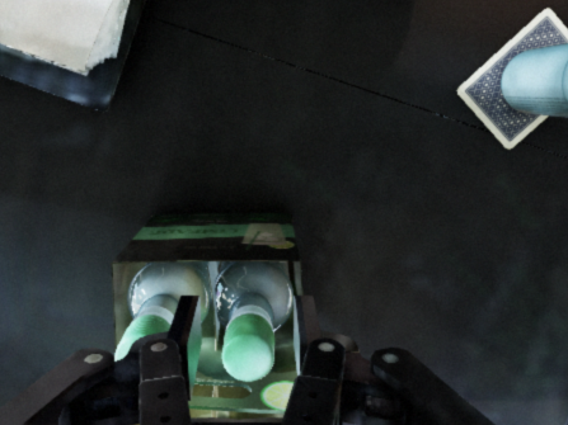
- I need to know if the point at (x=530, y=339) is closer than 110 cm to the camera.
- yes
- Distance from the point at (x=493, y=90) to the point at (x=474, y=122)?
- 2.7 cm
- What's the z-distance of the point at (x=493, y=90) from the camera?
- 38.1 cm
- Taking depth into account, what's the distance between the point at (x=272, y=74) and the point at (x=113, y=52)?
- 12.3 cm
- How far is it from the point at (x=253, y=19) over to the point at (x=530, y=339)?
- 34.0 cm
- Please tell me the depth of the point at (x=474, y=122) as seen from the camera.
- 38.9 cm
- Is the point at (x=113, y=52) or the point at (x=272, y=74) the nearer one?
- the point at (x=113, y=52)
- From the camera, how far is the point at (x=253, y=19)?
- 36.5 cm
